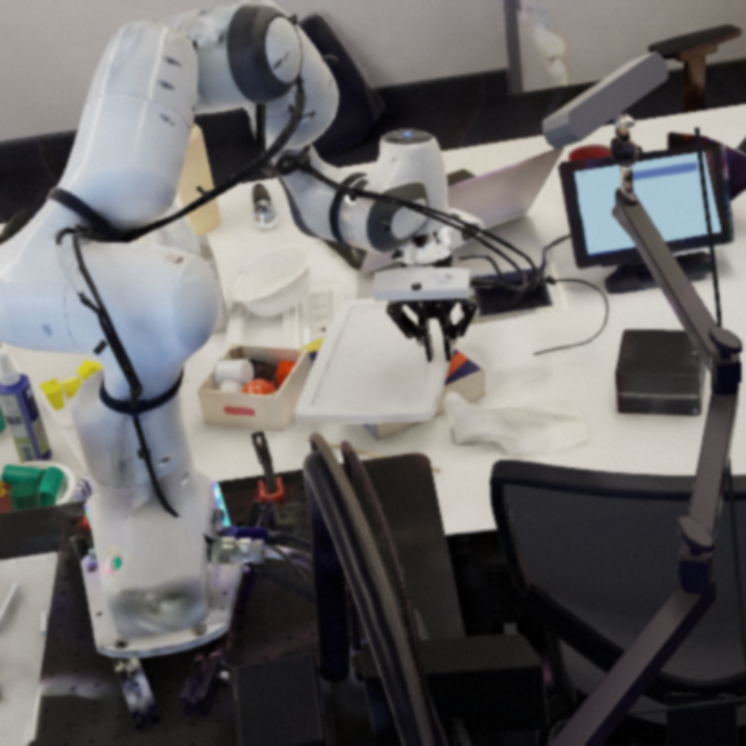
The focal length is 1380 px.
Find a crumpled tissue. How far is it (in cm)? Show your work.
Position in the image: (487, 425)
Edge pixels: (449, 419), (587, 431)
Size in pixels = √((587 − 449)² + (431 − 419)²) = 139 px
True size ≈ 19.4 cm
Distance from the camera = focal length × true size ÷ size in pixels = 1380 × 19.4 ÷ 139 = 192.6 cm
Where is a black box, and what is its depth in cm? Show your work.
Position in the image: (642, 364)
Edge pixels: (615, 373), (705, 373)
Size in pixels = 705 − 615 = 90 px
True size ≈ 12.2 cm
Distance from the camera = focal length × true size ÷ size in pixels = 1380 × 12.2 ÷ 90 = 187.1 cm
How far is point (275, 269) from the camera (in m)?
2.349
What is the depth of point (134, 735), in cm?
136.3
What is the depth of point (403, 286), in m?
1.854
